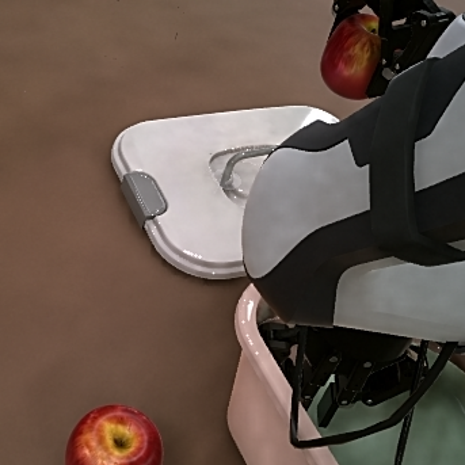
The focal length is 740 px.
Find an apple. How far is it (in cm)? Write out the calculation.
Pixel: (346, 71)
Endpoints: (339, 96), (363, 13)
Size in the image = √((363 − 339)² + (96 − 13)²) = 86 px
Real size ≈ 7.5 cm
Depth = focal length × real size / size in the image = 740 × 7.5 / 86 = 64.5 cm
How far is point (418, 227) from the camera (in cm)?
23.8
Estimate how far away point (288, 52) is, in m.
1.099
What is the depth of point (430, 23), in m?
0.580
